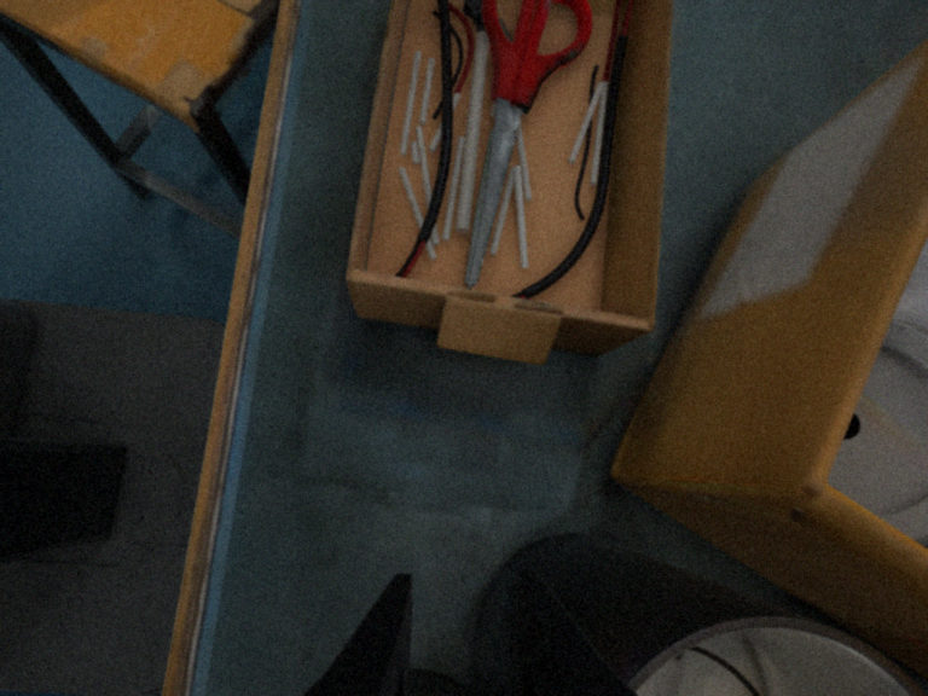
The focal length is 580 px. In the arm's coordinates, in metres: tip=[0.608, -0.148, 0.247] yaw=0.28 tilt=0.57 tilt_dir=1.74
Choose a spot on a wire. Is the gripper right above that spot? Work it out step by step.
Wire: pixel (424, 228)
Going straight down, the gripper lands at: (431, 512)
Error right in the image ≈ -0.010 m
Error up in the image ≈ 0.137 m
Image right, in the arm's axes = (cos(yaw), sin(yaw)) = (cos(0.28), sin(0.28)) = (0.961, 0.276)
Image up, in the arm's axes = (-sin(yaw), cos(yaw)) = (-0.276, 0.961)
Move = error right × image right + error up × image up = -0.010 × (0.961, 0.276) + 0.137 × (-0.276, 0.961) = (-0.047, 0.129) m
Goal = tip + move = (0.608, -0.148) + (-0.047, 0.129) = (0.561, -0.019) m
Distance to move = √((-0.047)² + 0.129²) = 0.137 m
Lined up (within 0.02 m)? 0.137 ≥ 0.02, so no
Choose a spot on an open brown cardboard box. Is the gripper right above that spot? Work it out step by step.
Open brown cardboard box: pixel (700, 459)
Going straight down, the gripper lands at: (431, 512)
Error right in the image ≈ 0.088 m
Error up in the image ≈ 0.029 m
Image right, in the arm's axes = (cos(yaw), sin(yaw)) = (cos(0.28), sin(0.28)) = (0.961, 0.276)
Image up, in the arm's axes = (-sin(yaw), cos(yaw)) = (-0.276, 0.961)
Move = error right × image right + error up × image up = 0.088 × (0.961, 0.276) + 0.029 × (-0.276, 0.961) = (0.077, 0.052) m
Goal = tip + move = (0.608, -0.148) + (0.077, 0.052) = (0.685, -0.096) m
Distance to move = √(0.077² + 0.052²) = 0.093 m
Lined up (within 0.02 m)? 0.093 ≥ 0.02, so no
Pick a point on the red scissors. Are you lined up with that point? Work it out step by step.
Red scissors: pixel (520, 56)
Going straight down, the gripper lands at: (431, 512)
Error right in the image ≈ 0.035 m
Error up in the image ≈ 0.235 m
Image right, in the arm's axes = (cos(yaw), sin(yaw)) = (cos(0.28), sin(0.28)) = (0.961, 0.276)
Image up, in the arm's axes = (-sin(yaw), cos(yaw)) = (-0.276, 0.961)
Move = error right × image right + error up × image up = 0.035 × (0.961, 0.276) + 0.235 × (-0.276, 0.961) = (-0.031, 0.235) m
Goal = tip + move = (0.608, -0.148) + (-0.031, 0.235) = (0.577, 0.087) m
Distance to move = √((-0.031)² + 0.235²) = 0.237 m
Lined up (within 0.02 m)? 0.237 ≥ 0.02, so no
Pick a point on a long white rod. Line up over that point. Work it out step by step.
Long white rod: pixel (480, 56)
Going straight down, the gripper lands at: (431, 512)
Error right in the image ≈ 0.015 m
Error up in the image ≈ 0.239 m
Image right, in the arm's axes = (cos(yaw), sin(yaw)) = (cos(0.28), sin(0.28)) = (0.961, 0.276)
Image up, in the arm's axes = (-sin(yaw), cos(yaw)) = (-0.276, 0.961)
Move = error right × image right + error up × image up = 0.015 × (0.961, 0.276) + 0.239 × (-0.276, 0.961) = (-0.052, 0.234) m
Goal = tip + move = (0.608, -0.148) + (-0.052, 0.234) = (0.556, 0.086) m
Distance to move = √((-0.052)² + 0.234²) = 0.240 m
Lined up before the move (within 0.02 m)? 0.240 ≥ 0.02, so no
